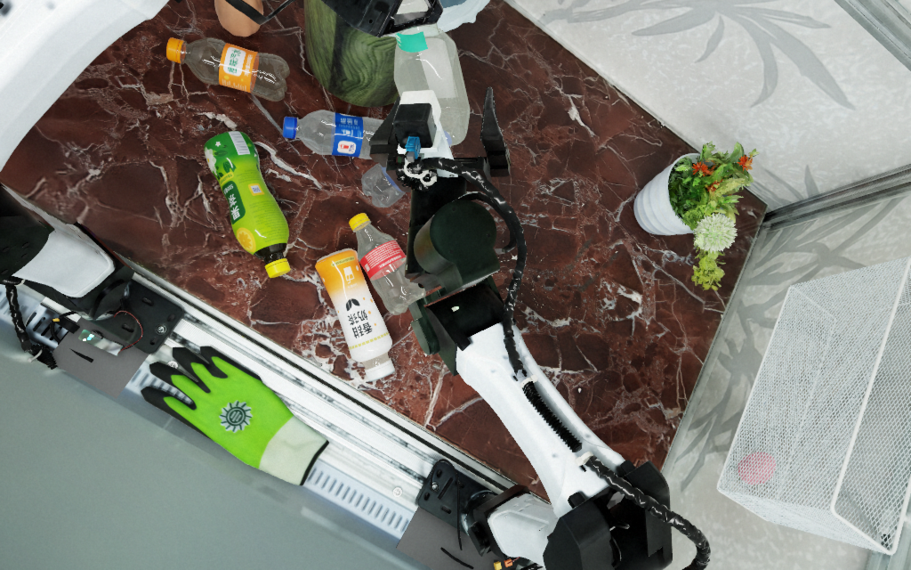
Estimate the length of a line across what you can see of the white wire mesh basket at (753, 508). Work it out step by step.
Real size ~ 34.2 cm
Opposite edges: (804, 531), (878, 266)
Size in the image = sqrt((878 - 804)**2 + (531 - 266)**2) = 275 px
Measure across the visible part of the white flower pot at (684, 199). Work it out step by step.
Real size ~ 17.1 cm
Opposite edges: (640, 191), (735, 221)
Size in the image = sqrt((735 - 640)**2 + (221 - 191)**2) = 100 px
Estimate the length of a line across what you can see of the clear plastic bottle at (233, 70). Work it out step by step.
Real size ~ 5.6 cm
Opposite edges: (229, 87), (239, 47)
Size in the image = sqrt((239 - 229)**2 + (87 - 47)**2) = 41 px
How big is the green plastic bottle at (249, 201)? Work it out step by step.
Real size ~ 18.0 cm
Opposite edges: (221, 133), (274, 260)
Size in the image = sqrt((274 - 221)**2 + (260 - 133)**2) = 138 px
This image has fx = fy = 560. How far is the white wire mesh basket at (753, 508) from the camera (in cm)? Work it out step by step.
Distance from the camera = focal length * real size / size in the image = 560 * 34.2 / 275 = 69.6 cm
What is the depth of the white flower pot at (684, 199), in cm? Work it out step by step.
Distance from the camera = focal length * real size / size in the image = 560 * 17.1 / 100 = 95.8 cm
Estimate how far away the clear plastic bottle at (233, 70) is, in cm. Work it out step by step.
Distance from the camera = focal length * real size / size in the image = 560 * 5.6 / 41 = 76.5 cm
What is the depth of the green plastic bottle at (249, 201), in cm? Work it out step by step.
Distance from the camera = focal length * real size / size in the image = 560 * 18.0 / 138 = 73.0 cm
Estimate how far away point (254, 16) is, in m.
0.386
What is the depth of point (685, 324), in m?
1.010
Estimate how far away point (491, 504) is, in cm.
71.0
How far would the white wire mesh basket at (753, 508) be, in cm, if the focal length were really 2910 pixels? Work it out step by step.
Distance from the camera = focal length * real size / size in the image = 2910 * 34.2 / 275 = 361.9 cm
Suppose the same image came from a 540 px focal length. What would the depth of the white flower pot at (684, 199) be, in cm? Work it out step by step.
Distance from the camera = focal length * real size / size in the image = 540 * 17.1 / 100 = 92.3 cm
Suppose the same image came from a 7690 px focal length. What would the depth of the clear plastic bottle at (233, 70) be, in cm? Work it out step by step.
Distance from the camera = focal length * real size / size in the image = 7690 * 5.6 / 41 = 1050.3 cm
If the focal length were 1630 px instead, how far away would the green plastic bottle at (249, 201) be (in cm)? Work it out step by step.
Distance from the camera = focal length * real size / size in the image = 1630 * 18.0 / 138 = 212.6 cm
